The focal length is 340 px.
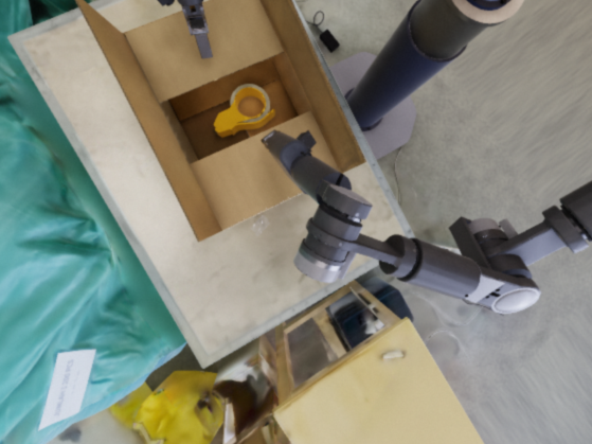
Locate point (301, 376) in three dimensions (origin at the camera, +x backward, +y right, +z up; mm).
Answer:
(-1668, 37, -753)

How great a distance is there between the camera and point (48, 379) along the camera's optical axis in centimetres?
73.4

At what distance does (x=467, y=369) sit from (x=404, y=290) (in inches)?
21.96

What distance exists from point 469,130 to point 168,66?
1.533 m

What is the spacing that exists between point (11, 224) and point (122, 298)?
1.208ft

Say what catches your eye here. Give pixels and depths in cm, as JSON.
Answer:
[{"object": "yellow tape dispenser", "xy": [229, 116], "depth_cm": 81.5}, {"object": "yellow plastic bag", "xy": [171, 413], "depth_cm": 131.9}]

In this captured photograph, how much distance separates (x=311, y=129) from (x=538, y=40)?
177.1 centimetres

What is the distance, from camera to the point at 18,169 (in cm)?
75.6

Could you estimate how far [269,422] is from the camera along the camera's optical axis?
136.8 cm

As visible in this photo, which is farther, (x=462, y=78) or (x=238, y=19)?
(x=462, y=78)

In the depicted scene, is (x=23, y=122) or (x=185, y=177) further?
(x=23, y=122)

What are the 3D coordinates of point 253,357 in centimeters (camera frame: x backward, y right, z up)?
(-133.9, -15.5, -52.4)

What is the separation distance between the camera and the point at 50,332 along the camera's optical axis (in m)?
0.695

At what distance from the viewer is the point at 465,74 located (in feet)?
5.446

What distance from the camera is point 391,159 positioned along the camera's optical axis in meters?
1.652

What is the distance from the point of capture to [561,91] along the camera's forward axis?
1.703 m

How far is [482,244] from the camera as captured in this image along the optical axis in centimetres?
52.6

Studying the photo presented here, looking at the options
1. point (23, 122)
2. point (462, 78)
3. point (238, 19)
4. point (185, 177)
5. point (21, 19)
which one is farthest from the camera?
point (462, 78)
